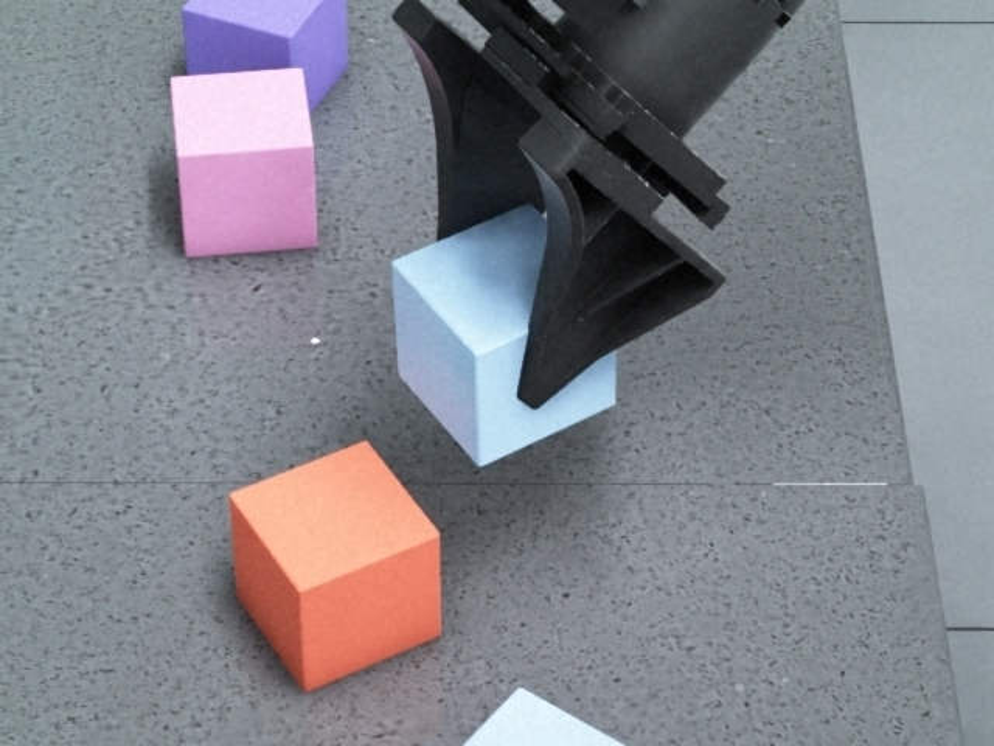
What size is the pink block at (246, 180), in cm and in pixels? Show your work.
Physical size ≈ 7.5 cm
Edges: (238, 73), (252, 253)
Size in pixels = √((252 − 238)² + (253 − 73)²) = 181 px
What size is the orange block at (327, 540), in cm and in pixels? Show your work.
Physical size ≈ 7.5 cm
Edges: (297, 467), (379, 661)
Size in pixels = √((379 − 297)² + (661 − 467)²) = 211 px
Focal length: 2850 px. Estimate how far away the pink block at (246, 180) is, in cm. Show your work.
Distance = focal length × physical size / size in pixels = 2850 × 7.5 / 181 = 118.1 cm
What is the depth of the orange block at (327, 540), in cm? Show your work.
Distance = focal length × physical size / size in pixels = 2850 × 7.5 / 211 = 101.3 cm
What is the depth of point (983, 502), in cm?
229.6
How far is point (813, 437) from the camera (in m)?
1.103
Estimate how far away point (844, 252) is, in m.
1.185
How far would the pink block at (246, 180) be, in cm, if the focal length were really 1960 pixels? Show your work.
Distance = focal length × physical size / size in pixels = 1960 × 7.5 / 181 = 81.2 cm
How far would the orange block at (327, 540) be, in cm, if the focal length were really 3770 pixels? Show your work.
Distance = focal length × physical size / size in pixels = 3770 × 7.5 / 211 = 134.0 cm
